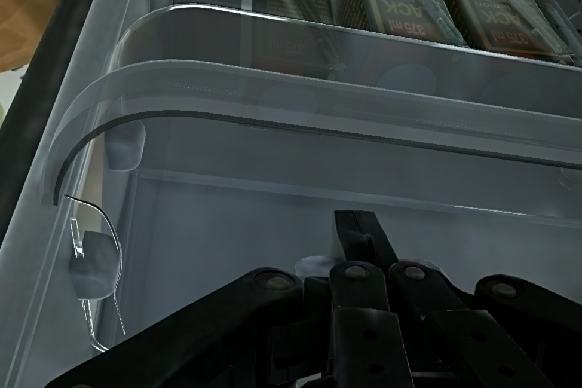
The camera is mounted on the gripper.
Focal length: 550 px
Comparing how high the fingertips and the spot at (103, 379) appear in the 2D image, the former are higher.
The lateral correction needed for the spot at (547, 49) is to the right.
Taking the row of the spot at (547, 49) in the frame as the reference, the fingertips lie below it.
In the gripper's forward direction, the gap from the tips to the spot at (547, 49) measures 145 mm.
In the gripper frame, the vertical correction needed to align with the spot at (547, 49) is 43 mm up.
